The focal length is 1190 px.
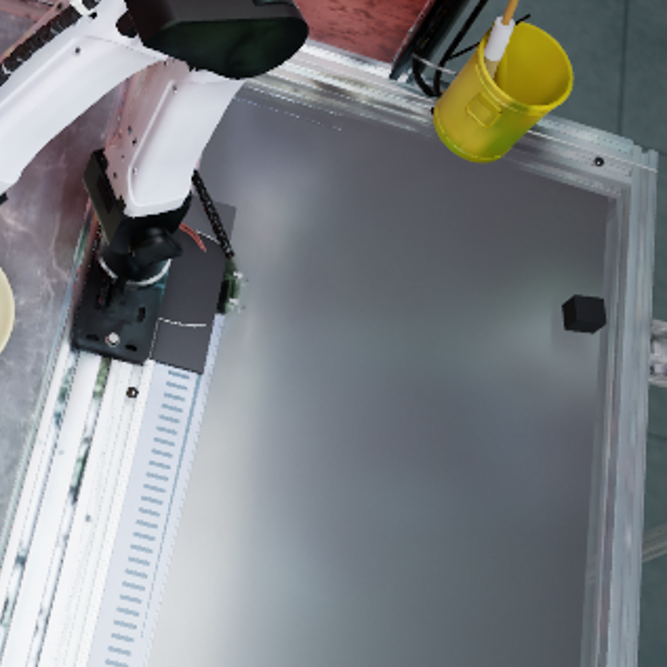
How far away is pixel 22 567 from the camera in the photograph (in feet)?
3.139

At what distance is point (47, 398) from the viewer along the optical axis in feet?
3.344

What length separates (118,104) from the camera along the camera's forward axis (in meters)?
1.174

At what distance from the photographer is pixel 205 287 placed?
1114 millimetres

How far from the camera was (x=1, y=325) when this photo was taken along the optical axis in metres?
1.020

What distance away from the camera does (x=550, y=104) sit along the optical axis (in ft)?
4.053

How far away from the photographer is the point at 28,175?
1104 millimetres

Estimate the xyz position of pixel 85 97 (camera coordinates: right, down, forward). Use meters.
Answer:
(-0.161, -0.153, 0.769)

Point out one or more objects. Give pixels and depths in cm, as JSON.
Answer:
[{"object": "yellow pail", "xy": [472, 118], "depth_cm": 122.3}]

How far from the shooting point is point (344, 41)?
1279mm
